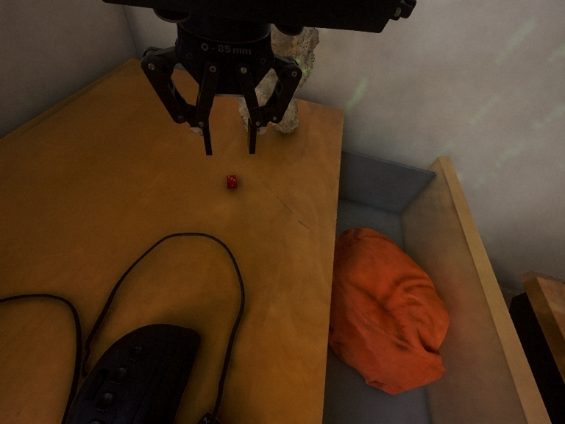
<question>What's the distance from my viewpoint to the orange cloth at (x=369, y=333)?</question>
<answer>343 mm.</answer>
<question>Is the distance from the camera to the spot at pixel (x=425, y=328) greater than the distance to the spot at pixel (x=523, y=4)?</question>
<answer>Nope.</answer>
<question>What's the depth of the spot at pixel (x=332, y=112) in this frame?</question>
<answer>525 mm.</answer>
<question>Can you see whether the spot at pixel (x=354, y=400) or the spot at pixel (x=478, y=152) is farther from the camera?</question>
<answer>The spot at pixel (x=478, y=152).</answer>
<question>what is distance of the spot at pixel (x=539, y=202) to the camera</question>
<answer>680 mm.</answer>
